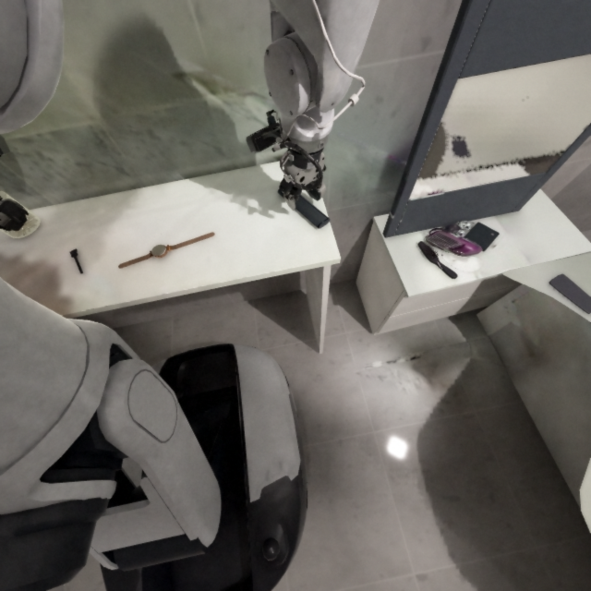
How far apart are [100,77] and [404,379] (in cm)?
136.4

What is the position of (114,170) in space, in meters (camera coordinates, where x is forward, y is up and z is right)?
(0.608, 0.306, -0.443)

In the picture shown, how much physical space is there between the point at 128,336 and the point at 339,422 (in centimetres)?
116.7

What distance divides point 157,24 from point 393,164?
24.83 inches

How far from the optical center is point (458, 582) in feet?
2.848

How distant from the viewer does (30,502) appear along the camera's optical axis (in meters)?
0.288

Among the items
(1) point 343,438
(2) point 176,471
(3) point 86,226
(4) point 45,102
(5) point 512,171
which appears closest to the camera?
(4) point 45,102

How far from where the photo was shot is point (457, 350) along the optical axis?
47.05 inches

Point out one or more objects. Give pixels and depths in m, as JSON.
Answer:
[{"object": "black flat square case", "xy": [480, 230], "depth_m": 0.866}, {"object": "rose gold wristwatch", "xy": [206, 236], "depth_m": 0.556}, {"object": "long black bar", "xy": [319, 223], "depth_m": 0.533}, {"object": "dark rectangular slab", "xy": [573, 290], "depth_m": 0.731}]

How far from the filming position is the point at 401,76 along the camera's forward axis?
0.547m

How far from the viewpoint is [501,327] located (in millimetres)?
1121

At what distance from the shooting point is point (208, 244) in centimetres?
54.9

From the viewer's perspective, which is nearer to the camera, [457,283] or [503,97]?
[503,97]

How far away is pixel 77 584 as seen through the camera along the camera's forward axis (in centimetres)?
93.3

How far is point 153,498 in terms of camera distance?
0.458 m

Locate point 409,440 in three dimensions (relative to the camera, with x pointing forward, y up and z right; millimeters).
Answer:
(1053, -615, 482)

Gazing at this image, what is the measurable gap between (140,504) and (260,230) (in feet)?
1.930

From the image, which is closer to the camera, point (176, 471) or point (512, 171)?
point (176, 471)
